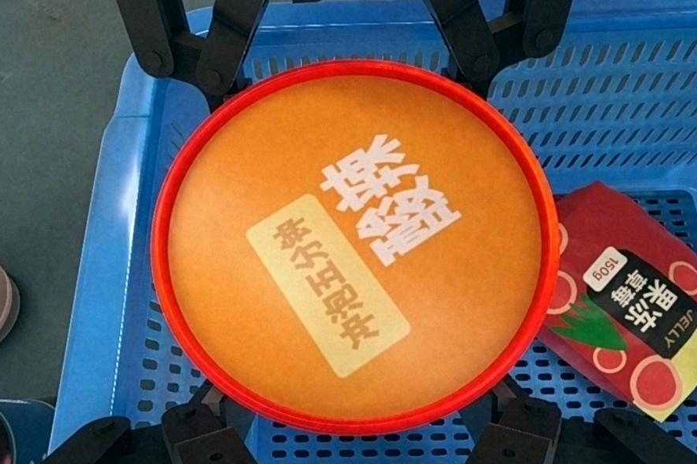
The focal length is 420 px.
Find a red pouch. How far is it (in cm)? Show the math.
Location: (648, 263)
Endpoints: (578, 371), (683, 242)
Apparent size = √((683 - 578)² + (371 - 242)²) = 166 px
Actual size ≈ 8.7 cm
Depth = focal length · actual size / apparent size = 420 · 8.7 / 166 = 22.0 cm
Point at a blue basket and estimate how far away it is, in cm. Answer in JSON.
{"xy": [604, 12], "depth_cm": 17.9}
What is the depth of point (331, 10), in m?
0.181
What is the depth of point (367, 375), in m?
0.111
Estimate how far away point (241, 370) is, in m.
0.113
